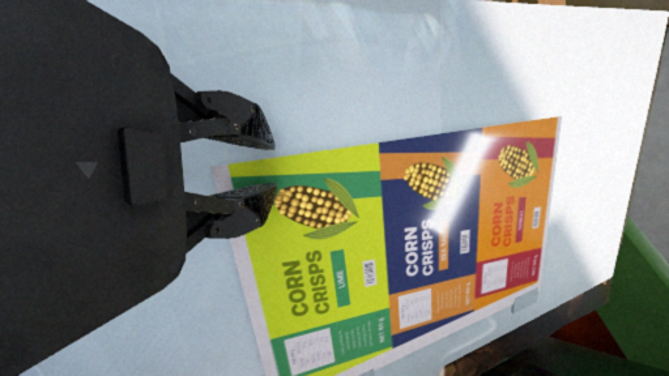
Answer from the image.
1. Along the viewing direction, how far away is the spot at x=264, y=85?
(A) 19.3 cm (B) 36.1 cm
A
2. Report the point-to-point distance between the printed sheet @ x=477, y=234 and the spot at x=115, y=375.
(A) 141.8 cm (B) 96.0 cm (C) 65.0 cm (D) 44.0 cm
D
3. Which would the camera see as farther away: the printed sheet @ x=477, y=234 or the spot at x=60, y=187?
(A) the spot at x=60, y=187 (B) the printed sheet @ x=477, y=234
B
4. What's the depth of the spot at x=278, y=209 in this frame?
(A) 21.6 cm (B) 34.4 cm (C) 13.5 cm (D) 54.8 cm
A
5. distance camera the spot at x=217, y=109
(A) 11.3 cm (B) 20.4 cm
A
6. What's the z-distance of the spot at x=115, y=375 from the camera?
(A) 37.2 cm (B) 20.0 cm
B
7. Does the camera see the spot at x=135, y=114 from a shorter distance than the spot at x=438, y=310?
(A) Yes (B) No
A
